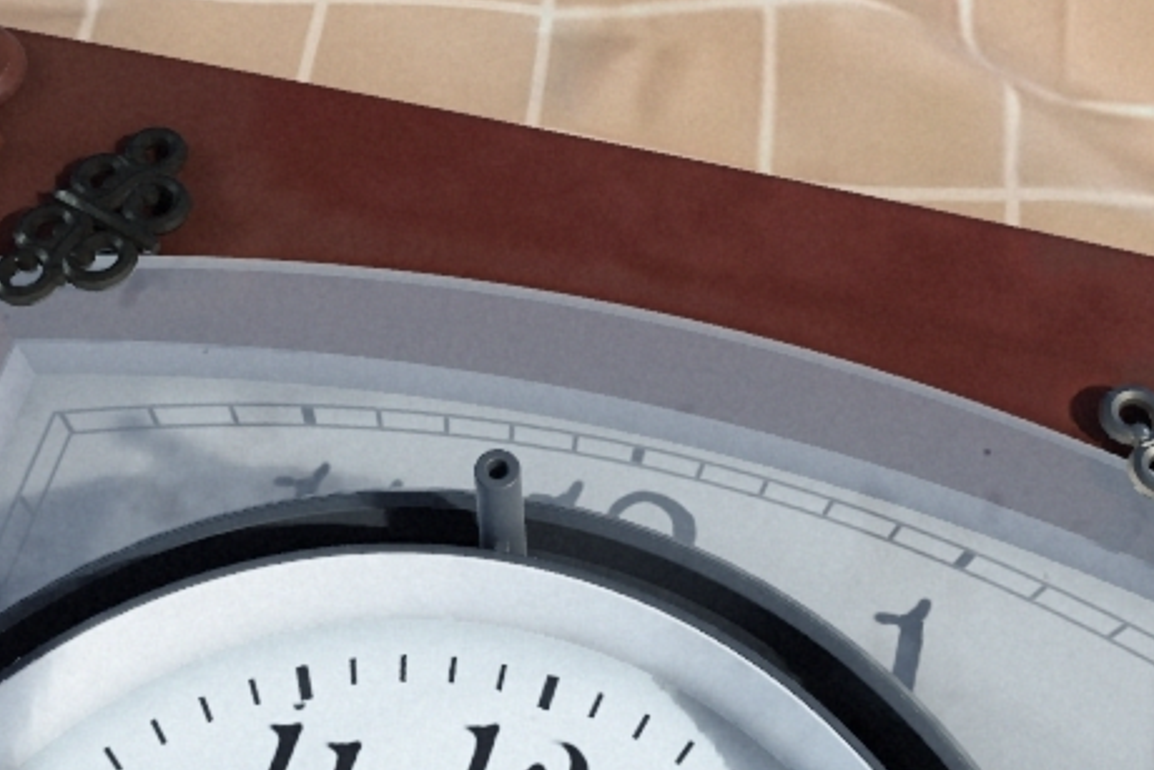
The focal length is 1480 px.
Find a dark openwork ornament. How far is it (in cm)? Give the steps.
Position in the image: (63, 252)
Opposite edges: (10, 305), (188, 144)
Size in the image = sqrt((188 - 10)**2 + (305 - 144)**2) = 240 px
Physical size ~ 4.4 cm
Distance = focal length * physical size / size in the image = 1480 * 4.4 / 240 = 27.1 cm
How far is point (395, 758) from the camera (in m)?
0.215
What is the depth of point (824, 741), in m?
0.201
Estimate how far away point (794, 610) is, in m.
0.218
